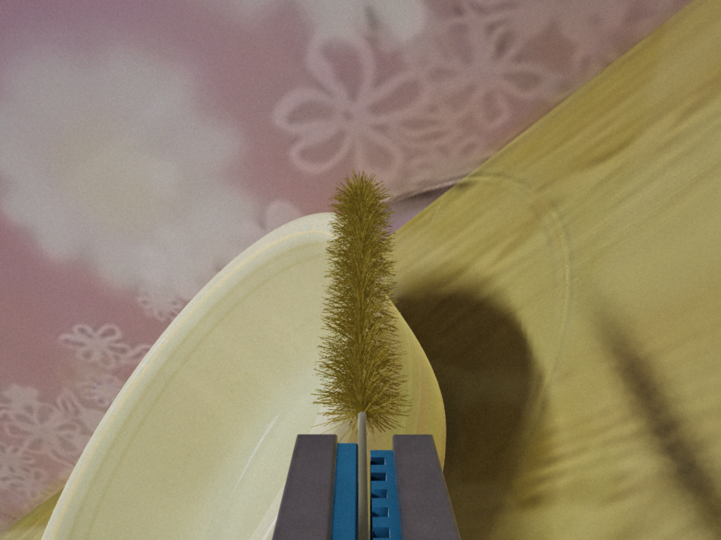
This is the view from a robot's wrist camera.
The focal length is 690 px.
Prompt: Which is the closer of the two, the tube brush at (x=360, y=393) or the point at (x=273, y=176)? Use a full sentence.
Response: Of the two, the tube brush at (x=360, y=393) and the point at (x=273, y=176), the one nearest the camera is the tube brush at (x=360, y=393).

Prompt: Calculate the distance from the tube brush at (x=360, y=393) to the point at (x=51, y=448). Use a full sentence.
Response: Measured in 3D, the distance from the tube brush at (x=360, y=393) to the point at (x=51, y=448) is 55.9 centimetres.

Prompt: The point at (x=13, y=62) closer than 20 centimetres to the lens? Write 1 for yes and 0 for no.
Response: 0

